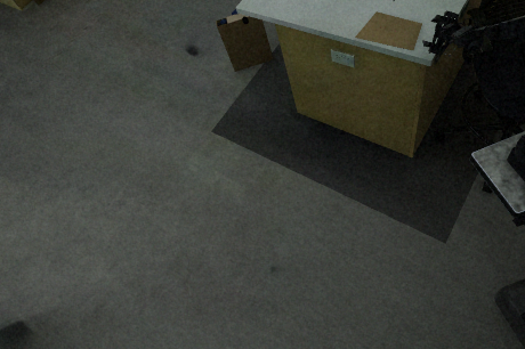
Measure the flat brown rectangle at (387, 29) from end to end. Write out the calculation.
Physical size ≈ 22.0 cm
Endpoints: (365, 24), (417, 37)
Size in the image = √((417 - 365)² + (37 - 24)²) = 54 px
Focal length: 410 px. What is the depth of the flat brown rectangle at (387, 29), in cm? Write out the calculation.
Distance from the camera = focal length · physical size / size in the image = 410 · 22.0 / 54 = 167.0 cm
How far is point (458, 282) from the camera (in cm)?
193.8
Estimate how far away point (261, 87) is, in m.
2.915
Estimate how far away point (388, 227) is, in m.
2.158
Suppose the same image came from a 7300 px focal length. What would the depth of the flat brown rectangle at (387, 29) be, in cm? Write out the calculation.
Distance from the camera = focal length · physical size / size in the image = 7300 · 22.0 / 54 = 2974.1 cm
